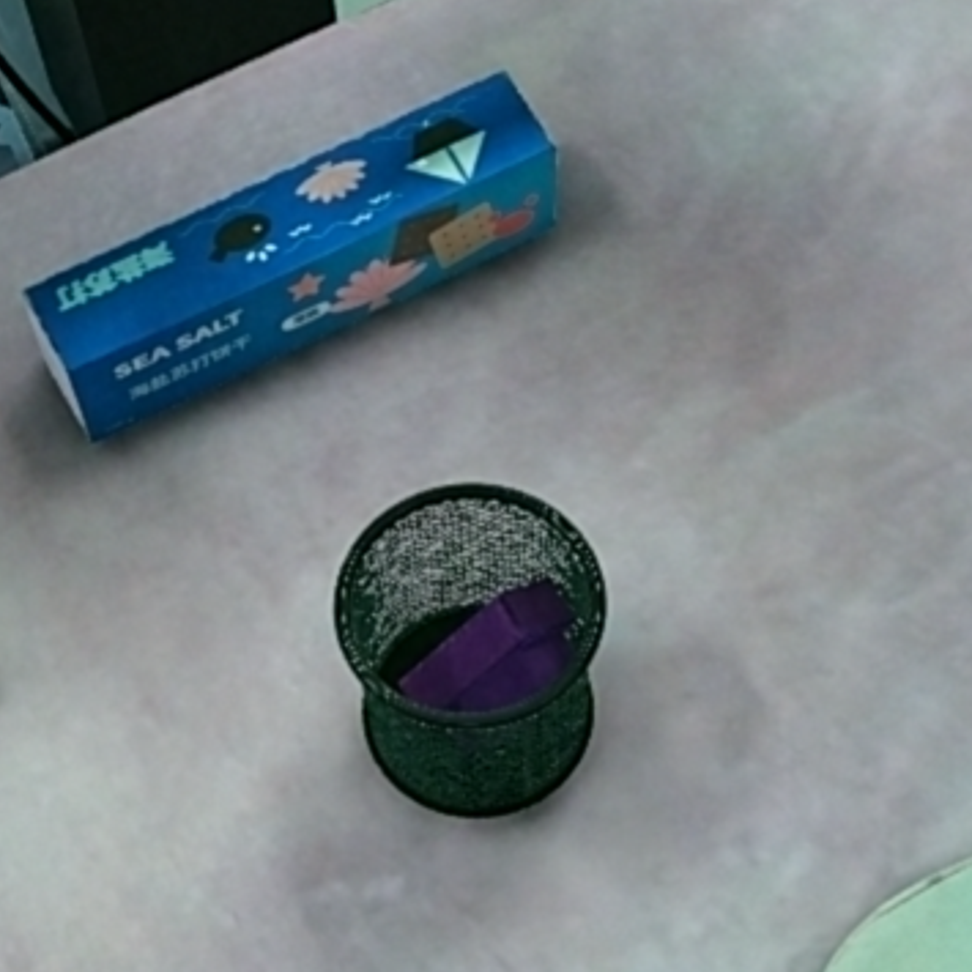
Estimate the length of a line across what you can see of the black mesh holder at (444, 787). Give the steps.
True size ≈ 8.4 cm
Opposite edges: (339, 650), (596, 650)
Size in the image = 596 − 339 = 257 px
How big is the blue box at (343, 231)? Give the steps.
True size ≈ 21.2 cm
Opposite edges: (50, 369), (547, 136)
Size in the image = √((547 − 50)² + (369 − 136)²) = 549 px
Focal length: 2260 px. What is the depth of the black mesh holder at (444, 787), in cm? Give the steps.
Depth = focal length × true size ÷ size in the image = 2260 × 8.4 ÷ 257 = 73.9 cm
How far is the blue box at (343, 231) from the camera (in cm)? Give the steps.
Depth = focal length × true size ÷ size in the image = 2260 × 21.2 ÷ 549 = 87.3 cm
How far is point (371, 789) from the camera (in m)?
0.828
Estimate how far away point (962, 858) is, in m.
0.793
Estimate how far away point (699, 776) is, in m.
0.816
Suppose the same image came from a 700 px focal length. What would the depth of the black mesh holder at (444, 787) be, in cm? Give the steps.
Depth = focal length × true size ÷ size in the image = 700 × 8.4 ÷ 257 = 22.9 cm
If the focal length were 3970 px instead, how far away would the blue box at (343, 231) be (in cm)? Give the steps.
Depth = focal length × true size ÷ size in the image = 3970 × 21.2 ÷ 549 = 153.3 cm
